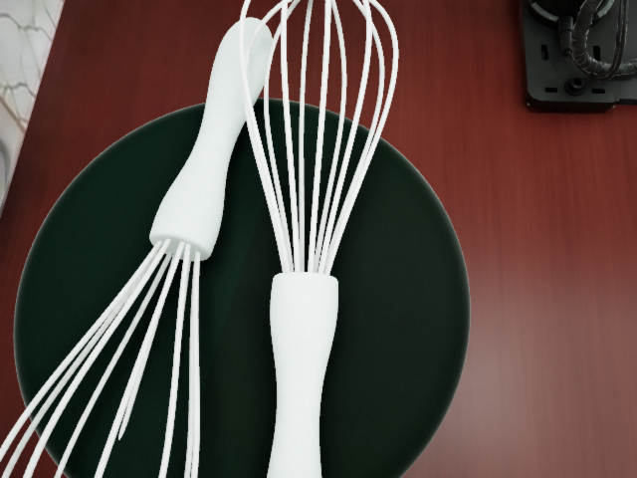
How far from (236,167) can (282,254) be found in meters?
0.05

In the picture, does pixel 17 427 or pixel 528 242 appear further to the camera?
pixel 528 242

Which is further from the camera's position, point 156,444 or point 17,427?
point 156,444

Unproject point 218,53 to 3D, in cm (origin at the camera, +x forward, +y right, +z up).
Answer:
(22.0, -3.7, 6.9)

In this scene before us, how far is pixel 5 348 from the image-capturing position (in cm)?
41.8

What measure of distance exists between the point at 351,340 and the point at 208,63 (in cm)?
36.6

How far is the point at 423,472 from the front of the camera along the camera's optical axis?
0.38 m

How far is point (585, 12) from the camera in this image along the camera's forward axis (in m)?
0.37

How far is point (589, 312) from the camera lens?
0.41m

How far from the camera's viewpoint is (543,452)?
0.38 metres

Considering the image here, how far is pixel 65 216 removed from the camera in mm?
215

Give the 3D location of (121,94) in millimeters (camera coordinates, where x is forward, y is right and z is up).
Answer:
(488, -163, 120)

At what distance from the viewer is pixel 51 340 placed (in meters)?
0.20

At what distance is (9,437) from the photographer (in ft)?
0.50

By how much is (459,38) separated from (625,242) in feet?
0.69

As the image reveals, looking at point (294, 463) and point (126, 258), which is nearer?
point (294, 463)

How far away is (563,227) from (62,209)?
0.35 meters

